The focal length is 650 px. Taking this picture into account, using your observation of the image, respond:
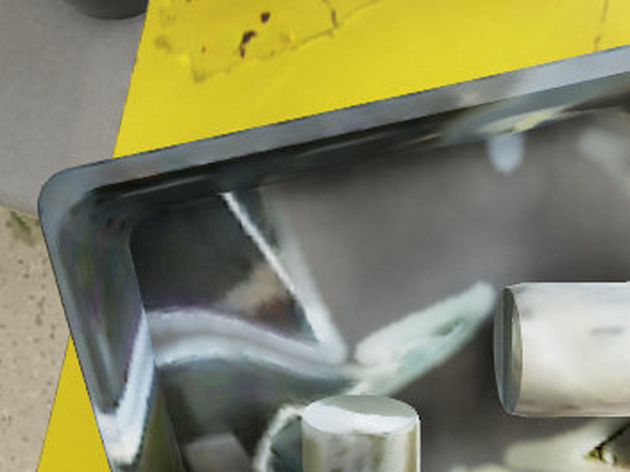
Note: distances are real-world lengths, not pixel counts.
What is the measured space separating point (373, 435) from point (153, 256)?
79mm

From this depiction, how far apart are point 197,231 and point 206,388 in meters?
0.045

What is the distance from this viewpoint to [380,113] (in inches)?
6.13

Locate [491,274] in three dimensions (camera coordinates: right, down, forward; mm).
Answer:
(49, 11, 181)

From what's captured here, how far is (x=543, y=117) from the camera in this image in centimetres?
17.1

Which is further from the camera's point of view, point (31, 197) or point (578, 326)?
point (31, 197)

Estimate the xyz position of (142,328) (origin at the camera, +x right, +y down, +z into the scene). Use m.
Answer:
(-0.048, 0.026, 0.179)

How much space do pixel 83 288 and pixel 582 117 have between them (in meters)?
0.136

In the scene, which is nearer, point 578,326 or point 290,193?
point 578,326

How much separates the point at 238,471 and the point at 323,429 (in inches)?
1.91

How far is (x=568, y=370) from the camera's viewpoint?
0.145 metres

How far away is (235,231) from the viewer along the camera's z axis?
0.180 m

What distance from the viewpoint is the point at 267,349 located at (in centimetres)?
18.1

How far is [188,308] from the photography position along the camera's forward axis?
182 millimetres

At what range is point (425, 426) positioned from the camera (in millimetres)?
185

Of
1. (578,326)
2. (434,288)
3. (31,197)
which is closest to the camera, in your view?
(578,326)

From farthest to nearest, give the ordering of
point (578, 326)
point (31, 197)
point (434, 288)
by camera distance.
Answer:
1. point (31, 197)
2. point (434, 288)
3. point (578, 326)

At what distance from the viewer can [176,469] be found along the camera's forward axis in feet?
0.592

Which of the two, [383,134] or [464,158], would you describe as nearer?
[383,134]

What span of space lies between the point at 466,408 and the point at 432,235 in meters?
0.053

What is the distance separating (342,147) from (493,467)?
0.346 feet

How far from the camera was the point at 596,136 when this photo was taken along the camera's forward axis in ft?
0.580

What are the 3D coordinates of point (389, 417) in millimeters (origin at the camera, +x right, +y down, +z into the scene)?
(18, 45, 157)
